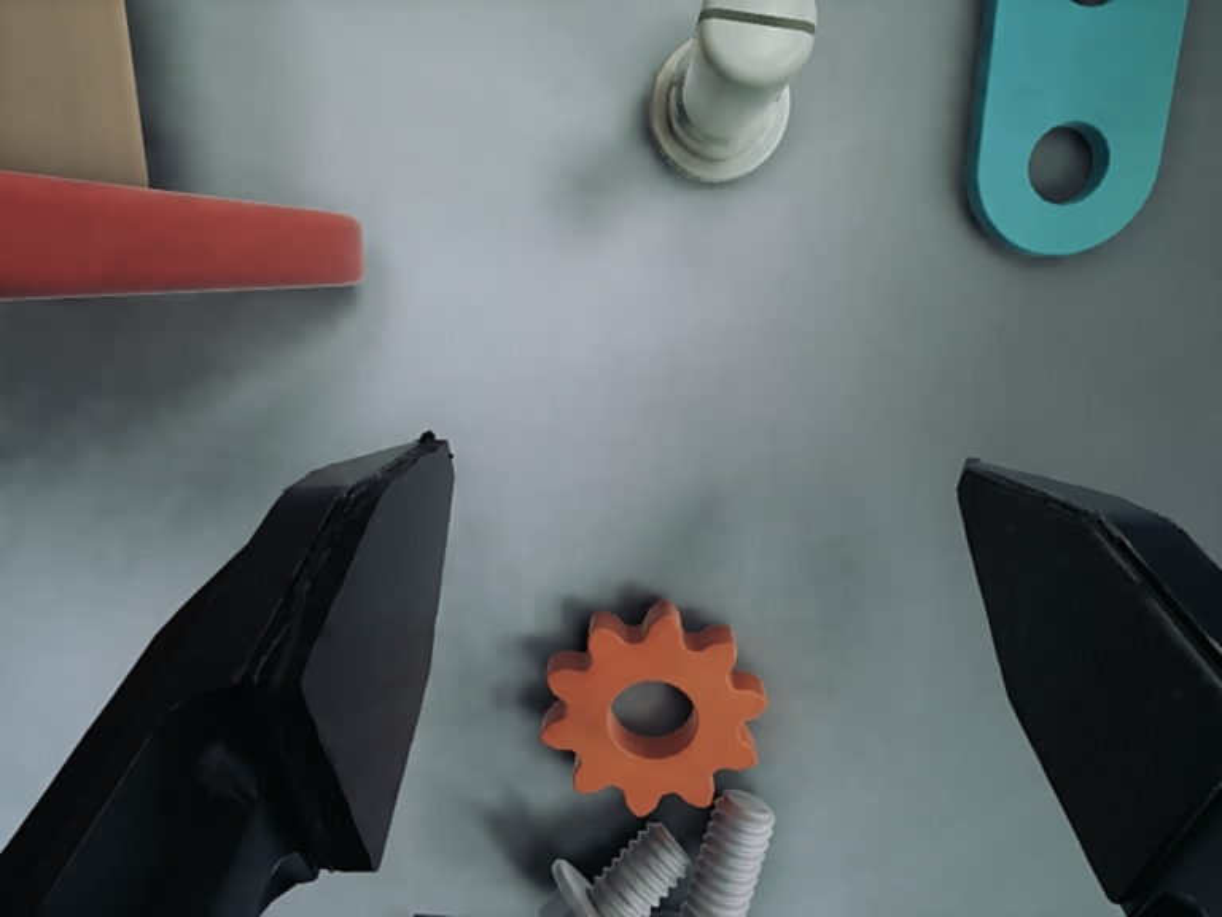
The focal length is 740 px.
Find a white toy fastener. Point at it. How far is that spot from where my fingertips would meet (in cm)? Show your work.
Where the fingertips would meet: pixel (699, 464), depth ≈ 10.5 cm
White toy fastener: pixel (715, 139), depth ≈ 13.5 cm
Forward = object depth - fingertip depth = 13.5 - 10.5 = 3.0 cm
Right of the fingertips ≈ 0.7 cm
Down from the fingertips ≈ -5.9 cm
Distance = √(forward² + right² + down²) = √(3.0² + 0.7² + (-5.9)²) = 6.7 cm
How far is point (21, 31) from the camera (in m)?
0.080
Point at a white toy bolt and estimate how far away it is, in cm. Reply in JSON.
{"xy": [669, 862], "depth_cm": 18.2}
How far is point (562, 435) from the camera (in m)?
0.169
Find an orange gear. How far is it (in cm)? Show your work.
Location: (686, 776)
Edge pixels: (542, 724), (765, 691)
Span in the image = √((765 - 542)² + (724 - 691)²) = 225 px
Actual span ≈ 5.4 cm
Distance from the camera = focal length × actual span / span in the image = 740 × 5.4 / 225 = 17.8 cm
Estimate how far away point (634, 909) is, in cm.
17.9
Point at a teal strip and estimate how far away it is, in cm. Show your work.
Location: (1062, 58)
Edge pixels: (972, 112), (1164, 134)
Span in the image = √((1164 - 972)² + (134 - 112)²) = 193 px
Actual span ≈ 3.6 cm
Distance from the camera = focal length × actual span / span in the image = 740 × 3.6 / 193 = 13.8 cm
